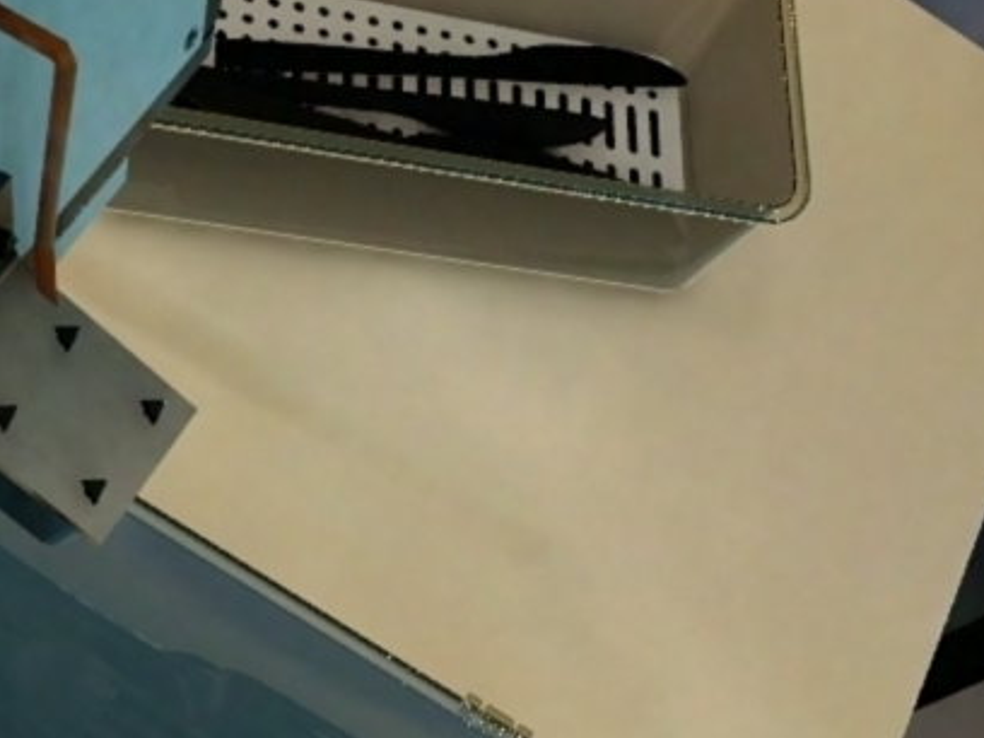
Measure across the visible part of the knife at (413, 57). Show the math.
True span ≈ 15.6 cm
Opposite edges: (215, 48), (675, 69)
Span in the image = sqrt((675 - 215)^2 + (69 - 48)^2) = 460 px
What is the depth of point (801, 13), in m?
0.59
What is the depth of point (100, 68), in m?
0.23
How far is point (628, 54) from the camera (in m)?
0.55
